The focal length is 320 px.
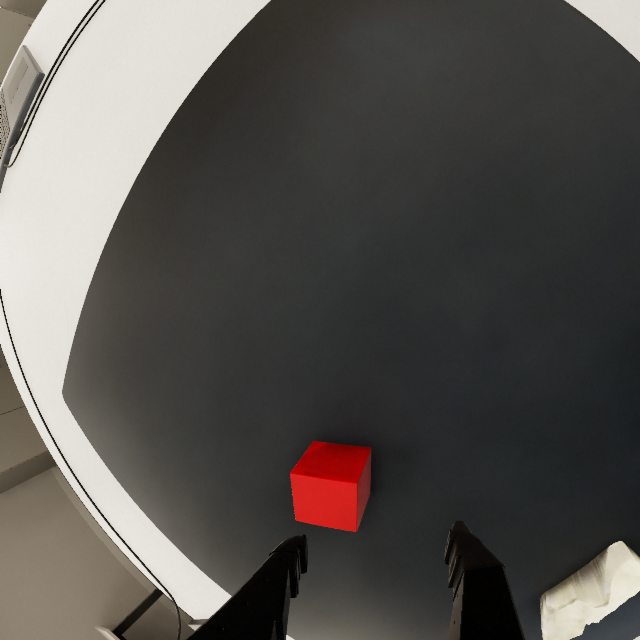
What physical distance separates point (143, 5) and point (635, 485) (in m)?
0.507

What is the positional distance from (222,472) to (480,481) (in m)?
0.149

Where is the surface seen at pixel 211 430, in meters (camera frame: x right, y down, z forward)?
(-0.065, 0.066, 0.174)

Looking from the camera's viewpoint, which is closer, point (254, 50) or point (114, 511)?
point (254, 50)

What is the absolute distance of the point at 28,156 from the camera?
0.237 metres

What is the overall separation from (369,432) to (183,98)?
0.218m

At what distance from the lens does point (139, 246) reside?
0.173 meters

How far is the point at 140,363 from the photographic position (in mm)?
188

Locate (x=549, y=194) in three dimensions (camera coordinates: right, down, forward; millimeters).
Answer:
(94, -52, 100)

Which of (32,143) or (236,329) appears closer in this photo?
(236,329)

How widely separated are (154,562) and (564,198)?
1.529 ft

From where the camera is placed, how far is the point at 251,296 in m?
0.151

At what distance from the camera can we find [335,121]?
0.124m

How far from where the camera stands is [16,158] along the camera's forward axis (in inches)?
9.81

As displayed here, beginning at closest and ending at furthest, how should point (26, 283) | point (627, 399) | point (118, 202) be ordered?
point (627, 399) < point (118, 202) < point (26, 283)

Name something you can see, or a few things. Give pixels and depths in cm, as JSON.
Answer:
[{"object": "red cube", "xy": [342, 482], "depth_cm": 11.7}, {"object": "white crumpled sheet", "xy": [547, 596], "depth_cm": 11.2}]

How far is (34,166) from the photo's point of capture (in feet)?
0.753

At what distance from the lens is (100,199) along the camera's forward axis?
0.186 meters
